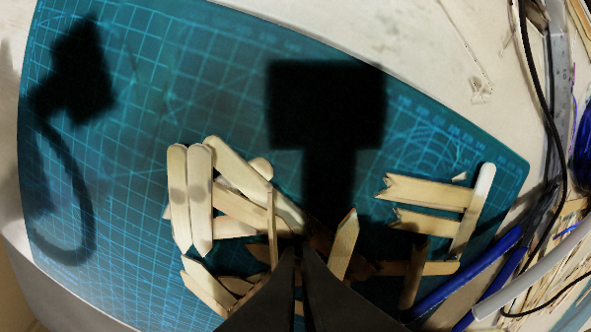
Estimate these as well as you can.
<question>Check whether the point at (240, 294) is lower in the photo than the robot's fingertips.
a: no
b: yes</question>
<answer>b</answer>
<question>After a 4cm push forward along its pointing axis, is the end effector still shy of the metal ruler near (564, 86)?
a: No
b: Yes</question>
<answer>a</answer>
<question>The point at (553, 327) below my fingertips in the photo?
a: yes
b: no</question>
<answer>a</answer>
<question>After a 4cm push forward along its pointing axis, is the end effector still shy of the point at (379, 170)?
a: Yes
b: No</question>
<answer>b</answer>
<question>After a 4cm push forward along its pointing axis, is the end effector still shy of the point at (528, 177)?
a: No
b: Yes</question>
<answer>a</answer>
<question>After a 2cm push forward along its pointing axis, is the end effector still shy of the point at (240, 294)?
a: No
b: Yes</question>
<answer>a</answer>
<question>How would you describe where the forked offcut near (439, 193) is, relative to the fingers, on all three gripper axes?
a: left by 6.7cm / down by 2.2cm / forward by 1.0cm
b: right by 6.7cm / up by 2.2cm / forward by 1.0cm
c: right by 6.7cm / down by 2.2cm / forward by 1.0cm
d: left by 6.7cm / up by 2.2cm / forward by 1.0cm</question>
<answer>b</answer>
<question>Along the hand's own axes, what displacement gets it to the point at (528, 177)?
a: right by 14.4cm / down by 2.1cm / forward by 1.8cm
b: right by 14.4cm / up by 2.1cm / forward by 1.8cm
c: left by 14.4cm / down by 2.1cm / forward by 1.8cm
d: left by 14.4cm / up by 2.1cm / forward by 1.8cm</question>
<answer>b</answer>
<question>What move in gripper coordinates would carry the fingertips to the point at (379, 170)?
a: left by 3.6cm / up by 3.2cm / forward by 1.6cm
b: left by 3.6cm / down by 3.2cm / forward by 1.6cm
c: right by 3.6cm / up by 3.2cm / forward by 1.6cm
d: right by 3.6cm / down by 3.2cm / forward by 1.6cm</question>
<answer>c</answer>
